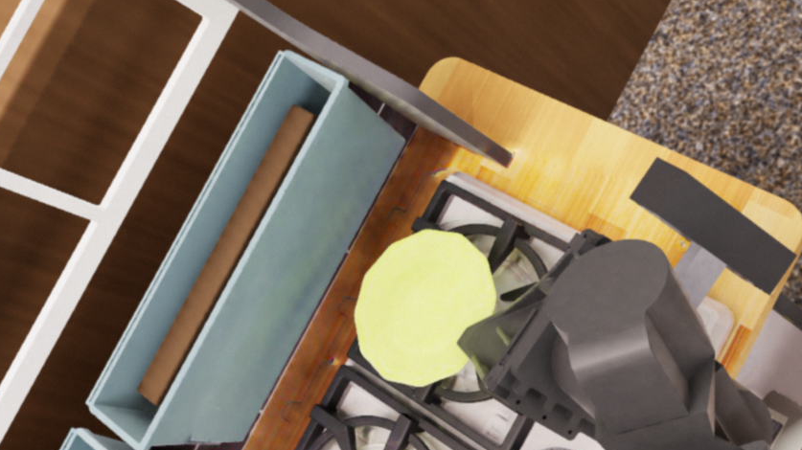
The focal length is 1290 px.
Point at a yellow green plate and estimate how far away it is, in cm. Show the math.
Position in the image: (398, 329)
Endpoints: (385, 378), (459, 233)
Size in the image = sqrt((459 - 385)^2 + (378 - 233)^2) = 163 px
Physical size: about 9.8 cm
Depth = focal length * physical size / size in the image = 1290 * 9.8 / 163 = 77.6 cm
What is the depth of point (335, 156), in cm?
78.7
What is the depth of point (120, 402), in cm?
78.7
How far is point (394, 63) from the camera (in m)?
1.109
